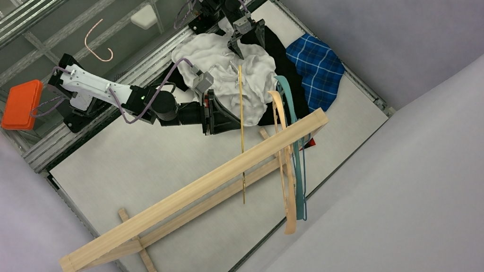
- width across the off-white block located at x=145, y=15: 9 centimetres
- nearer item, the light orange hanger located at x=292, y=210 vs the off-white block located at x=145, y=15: the light orange hanger
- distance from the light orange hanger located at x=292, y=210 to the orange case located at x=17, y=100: 111 centimetres
